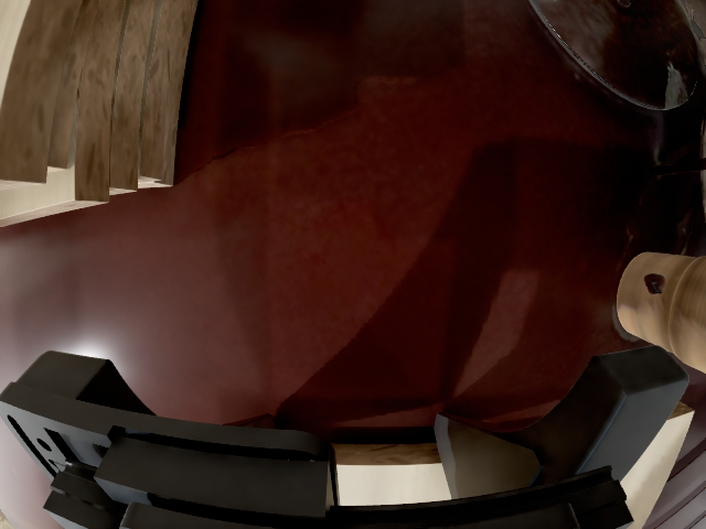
- Estimate, in the real 3D scene, the distance from the narrow plank seen at 148,161 to the spot at pixel 651,162.
- ~23.5 cm
- Estimate, in the real 3D scene, the distance from the spot at pixel 263,69 to the spot at pixel 141,211.
- ~8.4 cm
- Estimate, in the real 3D scene, the distance from the spot at pixel 393,9 to the spot at pixel 321,171.
- ~8.4 cm
- Estimate, in the real 3D scene, the distance from the spot at pixel 605,52 to the spot at pixel 429,399.
- ~19.6 cm
- Would you say the spot at pixel 141,211 lies more than 30 cm from where the camera is? Answer yes or no.
- no
- Depth reading at the narrow plank seen at 148,161?
- ~11.3 cm
